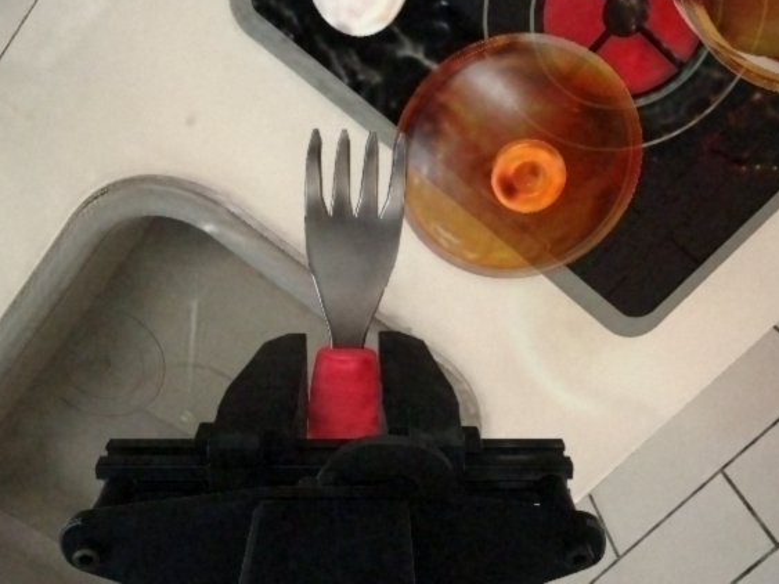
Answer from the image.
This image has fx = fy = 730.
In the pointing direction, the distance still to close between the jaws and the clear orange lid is 49 mm.
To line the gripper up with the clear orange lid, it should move 65 mm to the right and 44 mm up.
